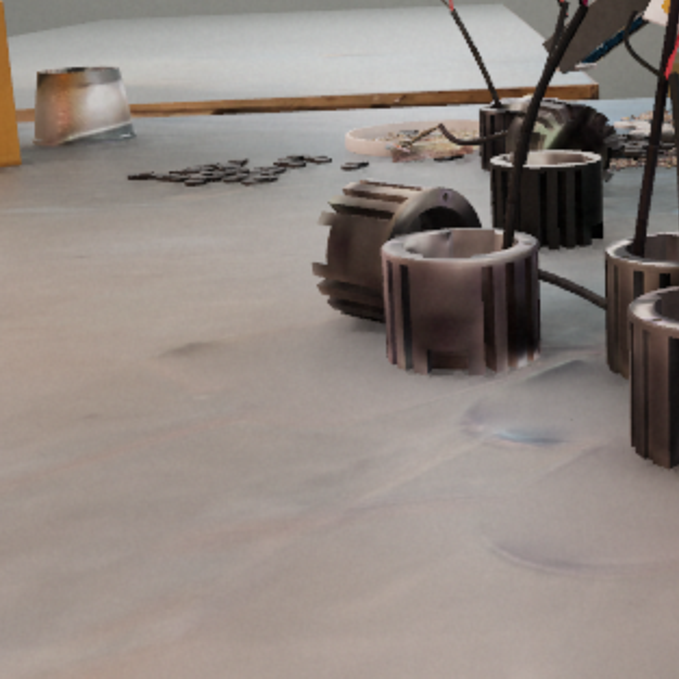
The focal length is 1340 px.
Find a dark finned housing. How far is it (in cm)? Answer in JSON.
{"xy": [473, 306], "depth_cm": 41.1}
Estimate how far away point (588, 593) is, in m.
0.27
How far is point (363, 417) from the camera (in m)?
0.38
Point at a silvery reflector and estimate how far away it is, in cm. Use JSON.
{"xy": [74, 92], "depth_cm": 99.9}
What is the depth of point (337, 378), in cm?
42.1
